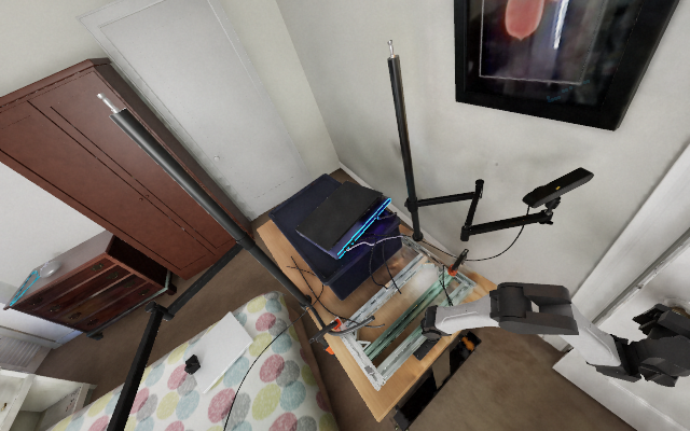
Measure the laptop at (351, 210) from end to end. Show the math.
Real size ≈ 36.4 cm
Opposite edges: (315, 245), (374, 189)
Size in pixels = √((374 - 315)² + (245 - 189)²) = 81 px
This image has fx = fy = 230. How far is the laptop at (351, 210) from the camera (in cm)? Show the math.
Distance from the camera = focal length · real size / size in pixels = 230 · 36.4 / 81 = 103.4 cm
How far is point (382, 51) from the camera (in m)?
1.200
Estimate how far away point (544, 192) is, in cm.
59.6
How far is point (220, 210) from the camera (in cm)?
65.3
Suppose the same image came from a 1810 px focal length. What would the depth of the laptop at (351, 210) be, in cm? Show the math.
Distance from the camera = focal length · real size / size in pixels = 1810 · 36.4 / 81 = 813.4 cm
